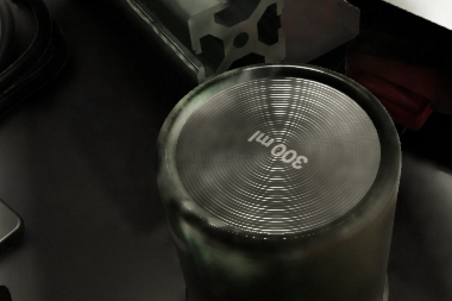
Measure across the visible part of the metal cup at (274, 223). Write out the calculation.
Real span: about 5.3 cm
Edge pixels: (169, 223), (393, 223)
Span in pixels = 393 - 169 = 224 px
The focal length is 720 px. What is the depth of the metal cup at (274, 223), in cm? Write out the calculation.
Depth = focal length * real span / span in pixels = 720 * 5.3 / 224 = 17.0 cm
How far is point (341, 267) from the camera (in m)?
0.167
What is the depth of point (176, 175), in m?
0.169
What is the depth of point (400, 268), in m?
0.232
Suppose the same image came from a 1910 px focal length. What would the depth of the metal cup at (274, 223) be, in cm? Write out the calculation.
Depth = focal length * real span / span in pixels = 1910 * 5.3 / 224 = 45.2 cm
